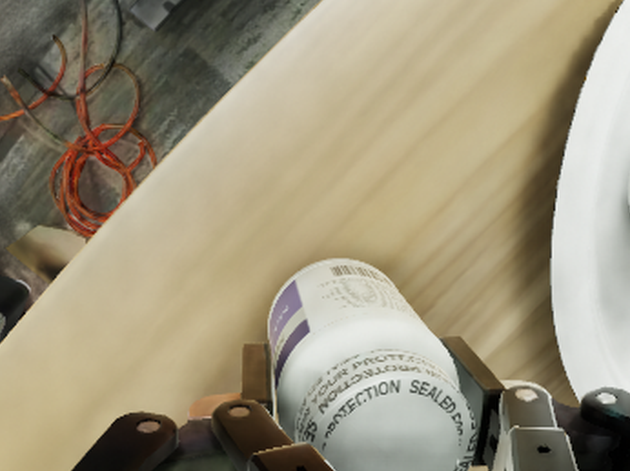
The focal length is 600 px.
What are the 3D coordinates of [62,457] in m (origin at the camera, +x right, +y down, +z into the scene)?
(-0.094, 0.083, 0.202)

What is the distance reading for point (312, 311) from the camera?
15.6 centimetres

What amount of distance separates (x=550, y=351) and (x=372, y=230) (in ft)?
0.285

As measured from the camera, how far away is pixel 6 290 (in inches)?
44.97

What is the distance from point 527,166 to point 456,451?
0.111 meters

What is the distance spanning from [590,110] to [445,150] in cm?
5.0

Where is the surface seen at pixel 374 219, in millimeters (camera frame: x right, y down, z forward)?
(19, -5, 196)

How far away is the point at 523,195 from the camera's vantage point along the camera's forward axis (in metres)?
0.200

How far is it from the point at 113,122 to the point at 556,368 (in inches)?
44.36

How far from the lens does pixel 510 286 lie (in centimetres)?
20.7

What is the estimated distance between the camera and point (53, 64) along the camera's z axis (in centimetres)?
113.9

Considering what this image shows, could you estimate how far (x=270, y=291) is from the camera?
19.7 cm

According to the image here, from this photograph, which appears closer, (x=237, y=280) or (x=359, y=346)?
(x=359, y=346)

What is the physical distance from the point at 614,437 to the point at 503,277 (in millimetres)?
92

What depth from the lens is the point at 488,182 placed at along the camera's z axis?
0.649ft

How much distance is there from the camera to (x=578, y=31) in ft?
0.623

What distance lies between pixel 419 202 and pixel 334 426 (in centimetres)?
9.7

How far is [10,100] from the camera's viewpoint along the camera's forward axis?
3.745 feet

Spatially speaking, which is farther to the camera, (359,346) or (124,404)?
(124,404)

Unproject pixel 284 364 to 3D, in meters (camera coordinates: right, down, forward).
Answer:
(-0.007, 0.032, 0.146)
